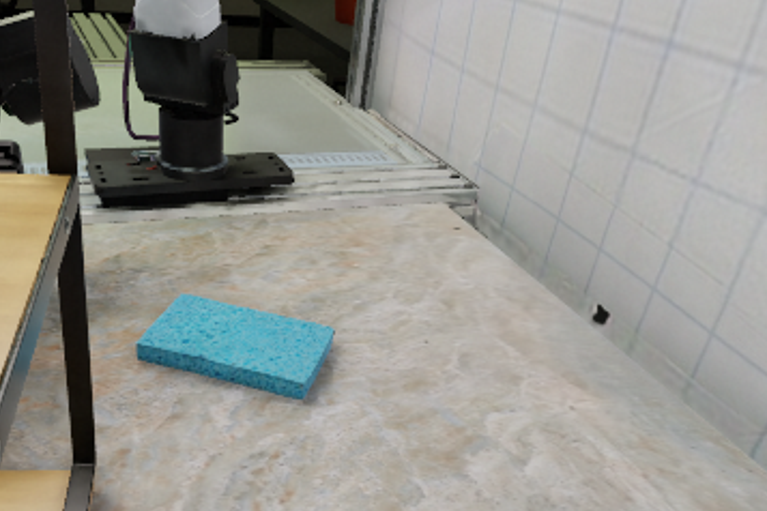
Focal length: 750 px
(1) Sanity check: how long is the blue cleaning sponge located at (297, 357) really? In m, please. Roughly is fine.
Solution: 0.12 metres
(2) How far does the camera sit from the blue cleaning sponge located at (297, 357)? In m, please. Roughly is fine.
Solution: 0.51 metres
